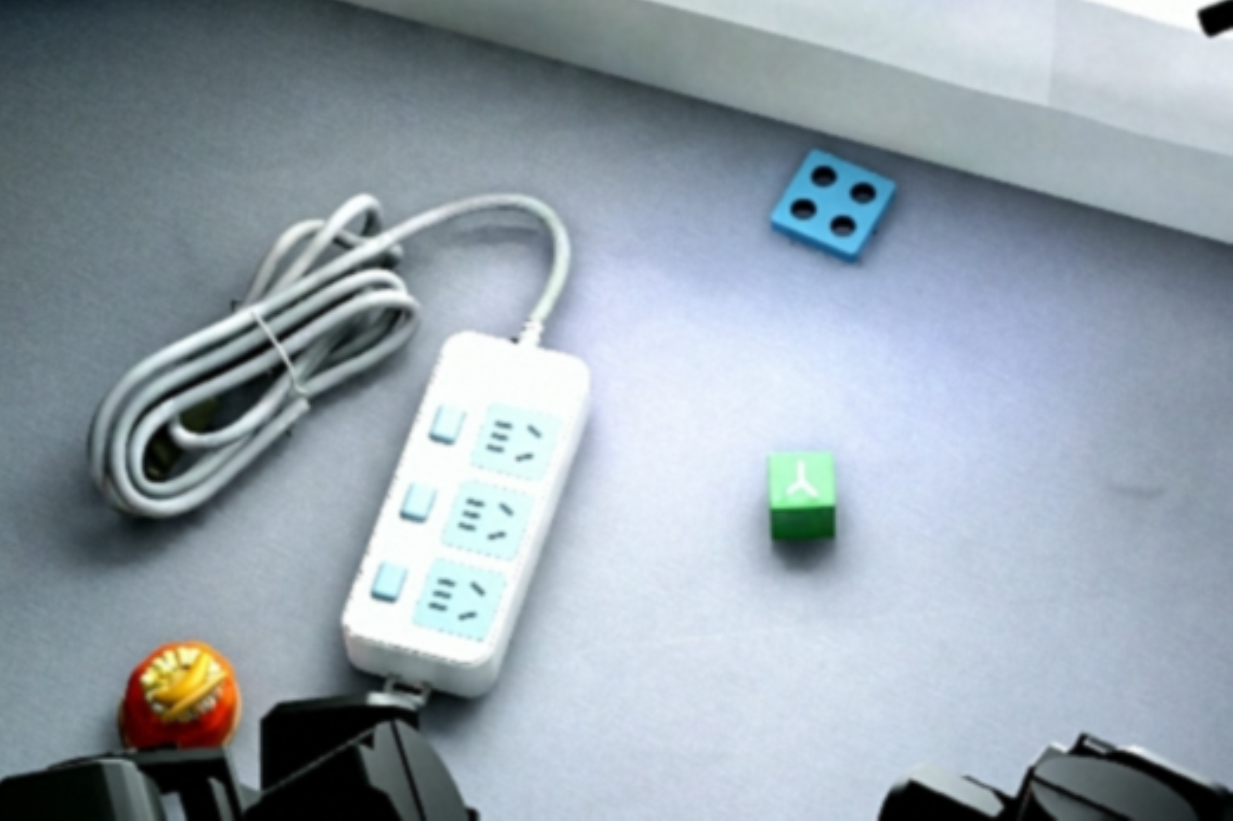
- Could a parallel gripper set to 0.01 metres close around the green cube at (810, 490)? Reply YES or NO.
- NO
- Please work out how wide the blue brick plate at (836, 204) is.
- 0.05 metres
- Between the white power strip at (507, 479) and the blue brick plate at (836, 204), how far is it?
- 0.22 metres
